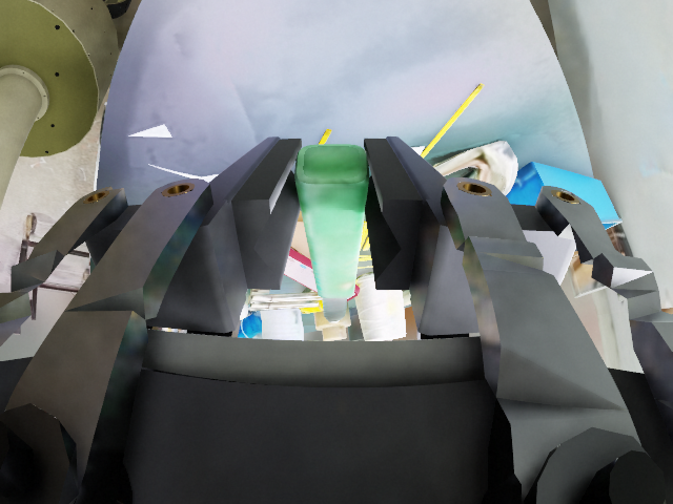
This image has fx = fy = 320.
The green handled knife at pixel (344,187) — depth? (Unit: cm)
Around 8.8cm
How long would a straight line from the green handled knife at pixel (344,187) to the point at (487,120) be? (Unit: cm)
Around 26.1cm
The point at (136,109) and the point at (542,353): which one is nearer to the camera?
The point at (542,353)
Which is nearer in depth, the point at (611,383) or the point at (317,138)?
The point at (611,383)
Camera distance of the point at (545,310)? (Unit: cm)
Around 2.4cm
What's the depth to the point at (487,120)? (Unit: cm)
Around 27.2cm
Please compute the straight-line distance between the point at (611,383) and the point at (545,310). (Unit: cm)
Around 0.9cm
